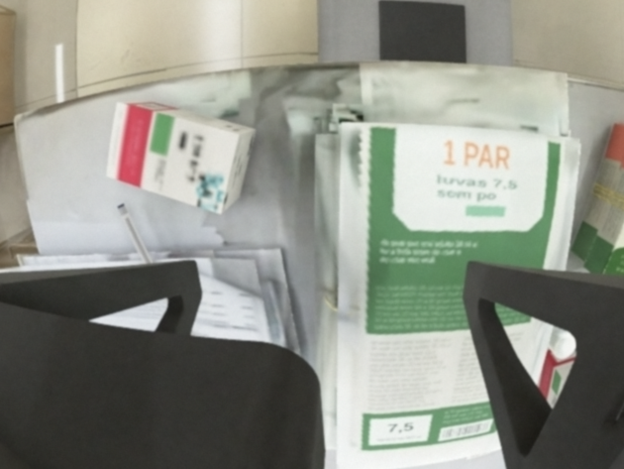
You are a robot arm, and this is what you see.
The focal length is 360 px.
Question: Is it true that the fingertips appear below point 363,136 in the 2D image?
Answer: Yes.

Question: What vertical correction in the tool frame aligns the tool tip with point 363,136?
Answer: 4.0 cm up.

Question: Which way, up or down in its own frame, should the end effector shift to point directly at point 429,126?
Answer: Up.

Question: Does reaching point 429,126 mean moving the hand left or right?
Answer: Right.

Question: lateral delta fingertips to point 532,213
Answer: 9.7 cm to the right.

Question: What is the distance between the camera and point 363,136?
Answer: ~15.1 cm.

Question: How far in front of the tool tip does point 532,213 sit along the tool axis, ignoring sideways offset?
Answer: ~5.4 cm.

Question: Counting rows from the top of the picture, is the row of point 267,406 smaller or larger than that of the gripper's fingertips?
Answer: Larger.

